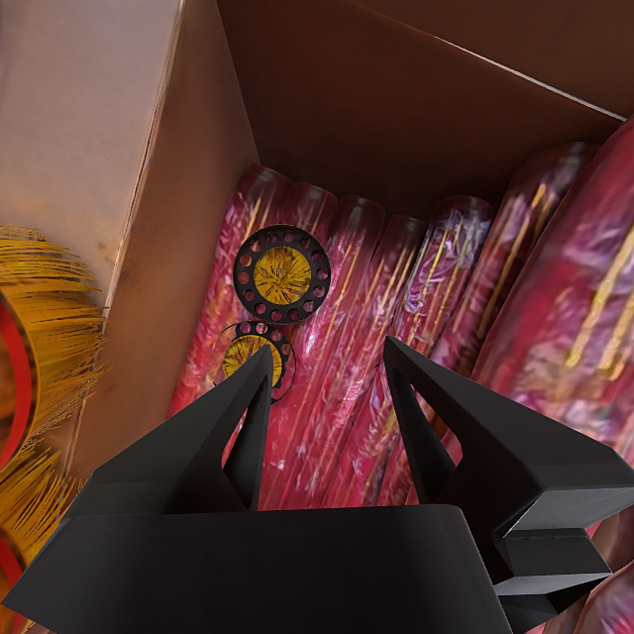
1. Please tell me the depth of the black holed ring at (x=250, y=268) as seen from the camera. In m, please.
0.405
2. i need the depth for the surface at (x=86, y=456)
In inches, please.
9.2
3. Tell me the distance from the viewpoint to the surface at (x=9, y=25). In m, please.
0.184
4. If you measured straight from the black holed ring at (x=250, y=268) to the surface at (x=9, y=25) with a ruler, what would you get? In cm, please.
29.2
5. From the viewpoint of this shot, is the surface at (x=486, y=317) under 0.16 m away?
No
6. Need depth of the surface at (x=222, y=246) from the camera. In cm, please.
40.7
